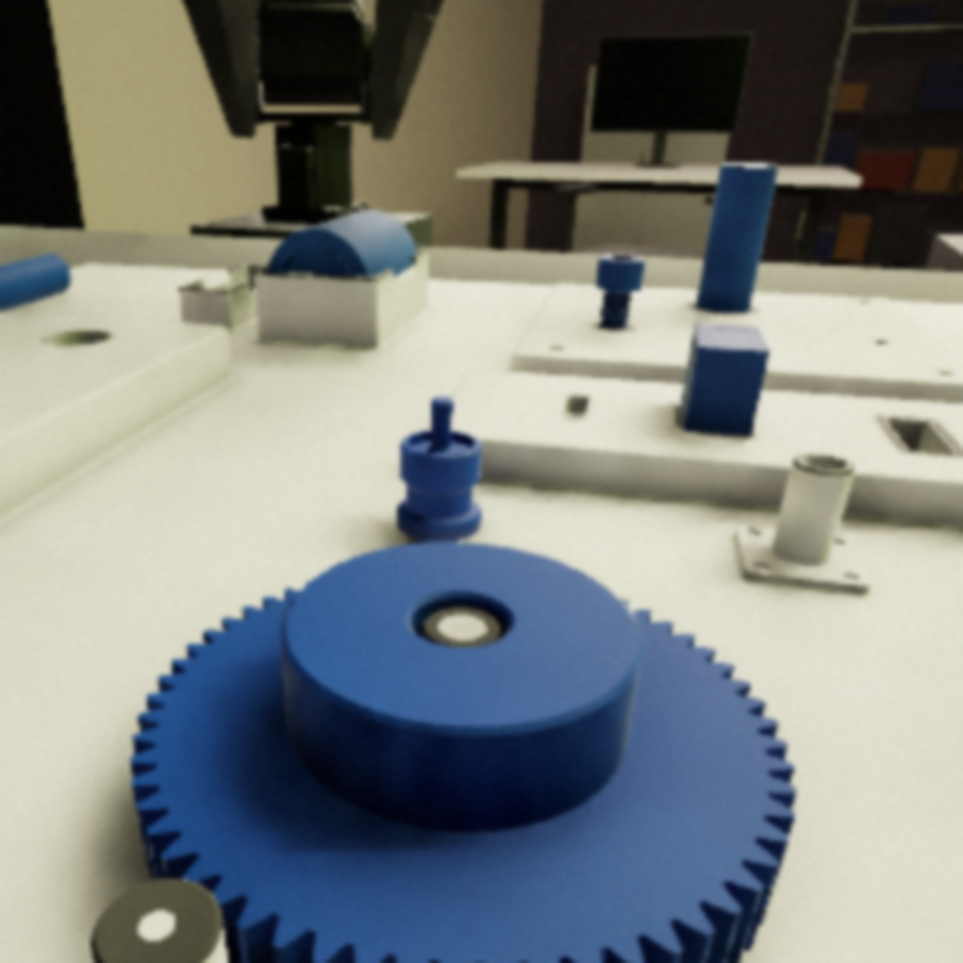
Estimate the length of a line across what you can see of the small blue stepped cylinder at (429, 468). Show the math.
Real size ≈ 1.3 cm
Edge pixels: (400, 468), (481, 468)
Apparent size = 481 − 400 = 81 px
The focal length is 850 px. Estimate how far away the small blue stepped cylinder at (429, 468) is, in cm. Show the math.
Depth = focal length × real size ÷ apparent size = 850 × 1.3 ÷ 81 = 13.6 cm
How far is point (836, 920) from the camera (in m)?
0.074
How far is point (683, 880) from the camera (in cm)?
6.5
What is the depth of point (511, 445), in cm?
15.8
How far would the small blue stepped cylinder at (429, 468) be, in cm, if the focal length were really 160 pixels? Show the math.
Depth = focal length × real size ÷ apparent size = 160 × 1.3 ÷ 81 = 2.6 cm
